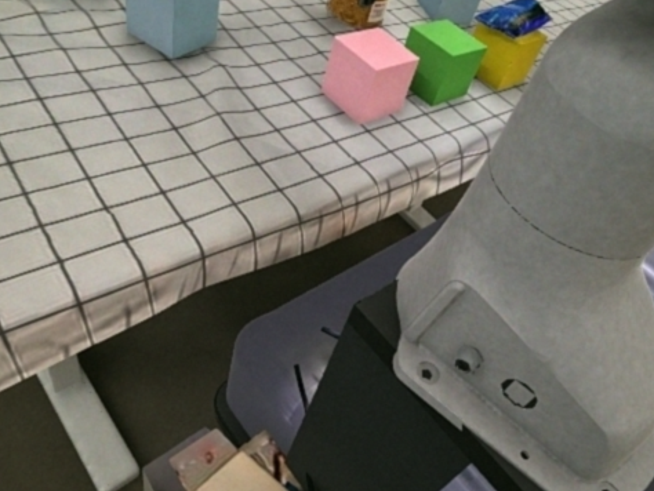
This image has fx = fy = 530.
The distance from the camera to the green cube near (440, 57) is 0.602 m.
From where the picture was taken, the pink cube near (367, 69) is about 0.540 m away.
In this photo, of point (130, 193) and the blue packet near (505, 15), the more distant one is the blue packet near (505, 15).
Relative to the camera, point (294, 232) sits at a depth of 0.478 m.
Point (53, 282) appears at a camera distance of 0.375 m.
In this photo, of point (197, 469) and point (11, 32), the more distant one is point (197, 469).
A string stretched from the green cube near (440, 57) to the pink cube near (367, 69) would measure 0.116 m.
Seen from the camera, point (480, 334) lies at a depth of 0.333 m.
